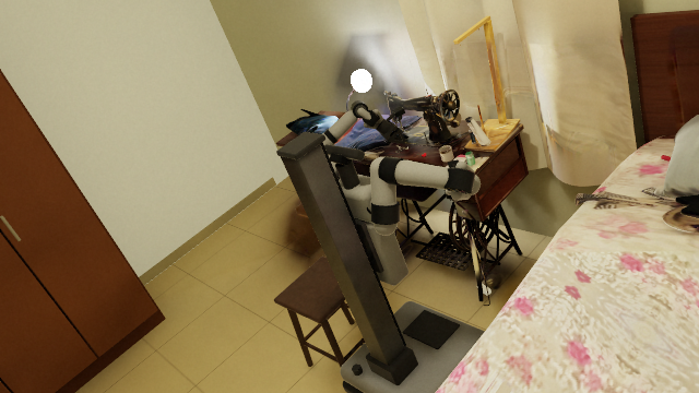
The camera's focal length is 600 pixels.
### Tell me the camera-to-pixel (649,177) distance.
Pixel (649,177) has a depth from the camera of 201 centimeters.

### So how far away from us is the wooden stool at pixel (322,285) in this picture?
The wooden stool at pixel (322,285) lies at roughly 261 centimeters from the camera.

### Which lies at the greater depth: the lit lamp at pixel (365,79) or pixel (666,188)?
Of the two, the lit lamp at pixel (365,79) and pixel (666,188), the farther is the lit lamp at pixel (365,79).

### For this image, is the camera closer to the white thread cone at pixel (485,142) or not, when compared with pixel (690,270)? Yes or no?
no

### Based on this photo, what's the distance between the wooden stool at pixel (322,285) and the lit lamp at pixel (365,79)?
A straight line from the wooden stool at pixel (322,285) to the lit lamp at pixel (365,79) would be 111 centimeters long.

